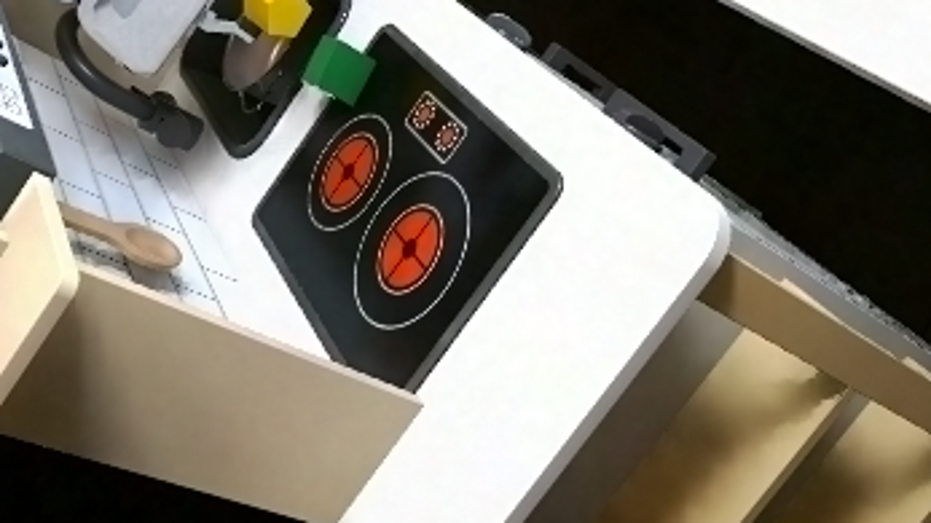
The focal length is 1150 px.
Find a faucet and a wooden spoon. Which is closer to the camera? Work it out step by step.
Faucet: at (95, 84), depth ≈ 99.4 cm
Wooden spoon: at (154, 248), depth ≈ 77.5 cm
Depths: 77.5 < 99.4
Closer: wooden spoon
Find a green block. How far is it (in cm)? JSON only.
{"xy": [339, 60], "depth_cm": 84.8}
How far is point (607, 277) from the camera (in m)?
0.611
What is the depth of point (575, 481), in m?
0.758
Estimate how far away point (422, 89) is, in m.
0.806
